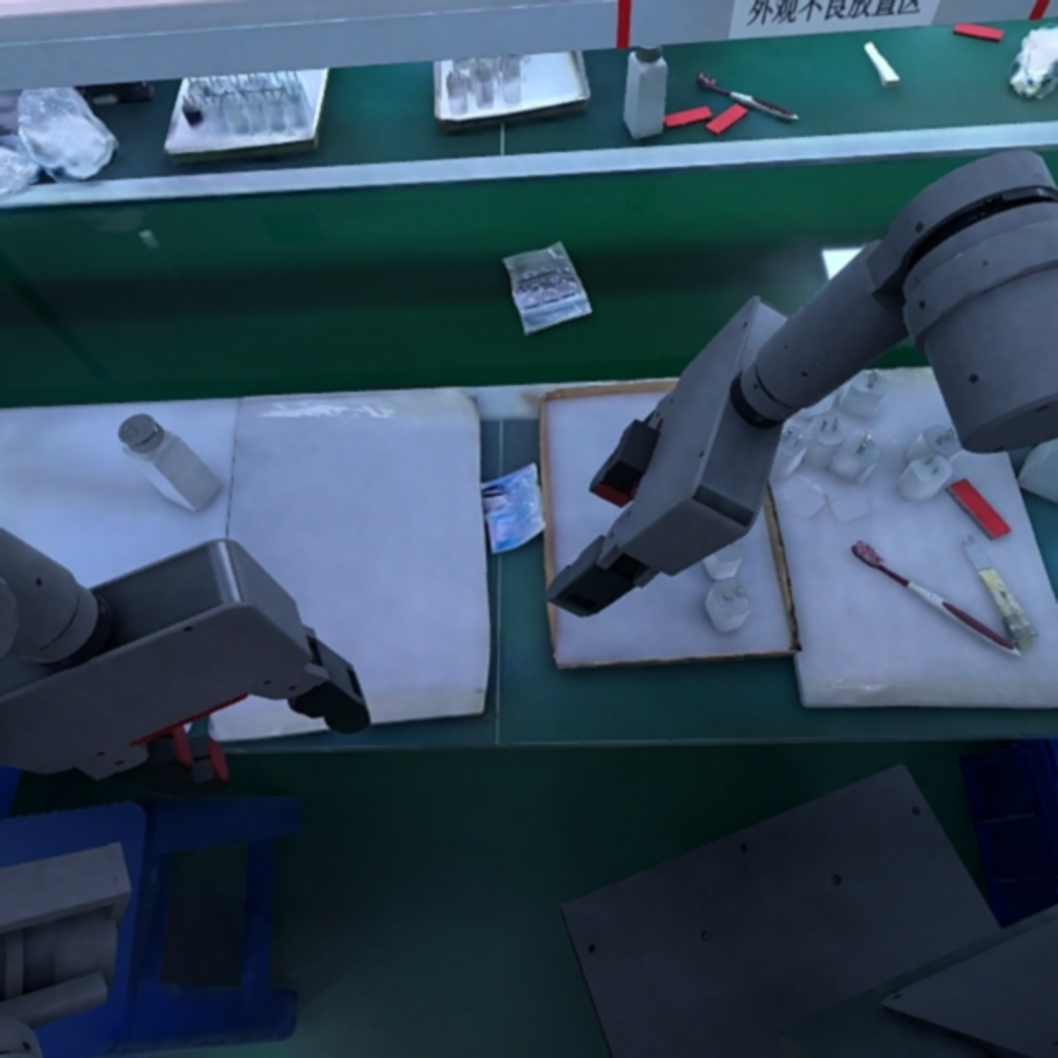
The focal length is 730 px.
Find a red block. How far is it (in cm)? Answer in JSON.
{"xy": [986, 514], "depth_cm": 80.3}
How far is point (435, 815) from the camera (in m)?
1.413
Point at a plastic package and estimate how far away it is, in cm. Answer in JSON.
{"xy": [538, 283], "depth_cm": 102.2}
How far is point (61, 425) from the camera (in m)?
0.958
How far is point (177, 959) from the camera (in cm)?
132.8
